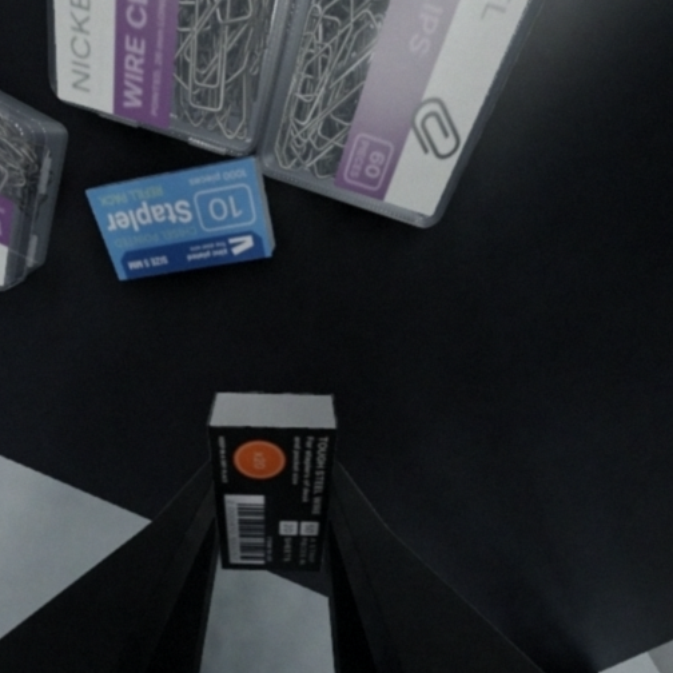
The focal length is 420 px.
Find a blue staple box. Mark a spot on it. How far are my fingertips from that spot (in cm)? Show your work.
Where the fingertips would meet: pixel (273, 477), depth ~ 11.3 cm
Blue staple box: pixel (223, 223), depth ~ 12.5 cm
Forward = object depth - fingertip depth = 12.5 - 11.3 = 1.2 cm
Right of the fingertips ~ -1.5 cm
Down from the fingertips ~ -7.2 cm
Straight-line distance = sqrt(forward**2 + right**2 + down**2) = sqrt(1.2**2 + (-1.5)**2 + (-7.2)**2) = 7.5 cm
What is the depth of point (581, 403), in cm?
16.4
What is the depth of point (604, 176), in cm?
12.3
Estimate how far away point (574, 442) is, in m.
0.174
